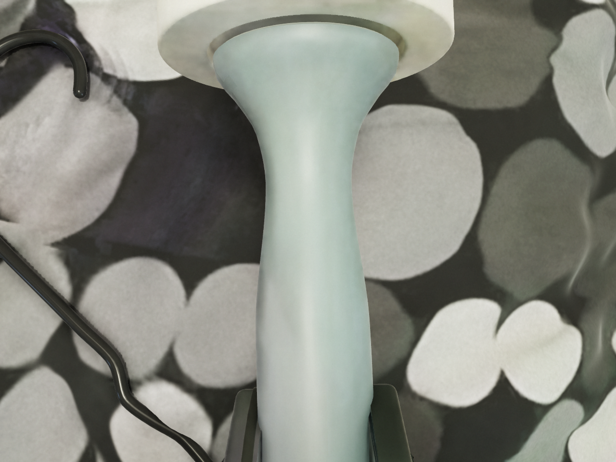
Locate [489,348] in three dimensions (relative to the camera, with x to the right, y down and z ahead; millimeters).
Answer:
(88, 57, 309)

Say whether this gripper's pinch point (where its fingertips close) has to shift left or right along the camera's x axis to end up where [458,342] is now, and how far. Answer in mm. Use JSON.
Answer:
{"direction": "right", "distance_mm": 67}

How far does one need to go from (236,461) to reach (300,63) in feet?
0.243

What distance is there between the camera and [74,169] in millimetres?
293

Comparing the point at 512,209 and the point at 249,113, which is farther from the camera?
the point at 512,209

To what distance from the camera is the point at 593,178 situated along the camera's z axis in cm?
34.2

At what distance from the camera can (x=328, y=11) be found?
114mm

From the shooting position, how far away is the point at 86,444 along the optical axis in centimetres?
28.5

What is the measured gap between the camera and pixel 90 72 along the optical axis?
1.007 ft

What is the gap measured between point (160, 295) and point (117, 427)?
2.36 inches

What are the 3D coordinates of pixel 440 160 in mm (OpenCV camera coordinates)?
(62, -33, 298)

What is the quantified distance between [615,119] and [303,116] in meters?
0.304

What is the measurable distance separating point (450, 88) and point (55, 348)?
0.220 metres

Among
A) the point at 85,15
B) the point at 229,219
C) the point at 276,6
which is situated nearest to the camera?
the point at 276,6

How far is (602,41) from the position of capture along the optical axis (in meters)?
0.356

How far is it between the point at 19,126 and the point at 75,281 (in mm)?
79

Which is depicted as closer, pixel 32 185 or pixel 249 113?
pixel 249 113

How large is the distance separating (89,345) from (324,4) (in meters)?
0.221

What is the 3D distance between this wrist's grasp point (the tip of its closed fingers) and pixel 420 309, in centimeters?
15.4

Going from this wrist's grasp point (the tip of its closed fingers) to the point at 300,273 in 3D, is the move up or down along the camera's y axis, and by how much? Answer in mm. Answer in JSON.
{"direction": "up", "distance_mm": 34}

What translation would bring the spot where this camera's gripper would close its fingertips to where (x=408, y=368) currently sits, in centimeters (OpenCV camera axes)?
(4.3, 2.0, 14.6)

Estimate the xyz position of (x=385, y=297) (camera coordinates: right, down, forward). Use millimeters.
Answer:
(35, 30, 289)

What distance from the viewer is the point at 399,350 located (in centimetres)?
28.2

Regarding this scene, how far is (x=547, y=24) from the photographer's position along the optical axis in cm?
33.3

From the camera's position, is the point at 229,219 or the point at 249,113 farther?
the point at 229,219

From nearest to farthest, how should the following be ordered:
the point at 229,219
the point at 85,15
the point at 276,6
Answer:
the point at 276,6
the point at 229,219
the point at 85,15

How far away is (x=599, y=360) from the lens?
348 millimetres
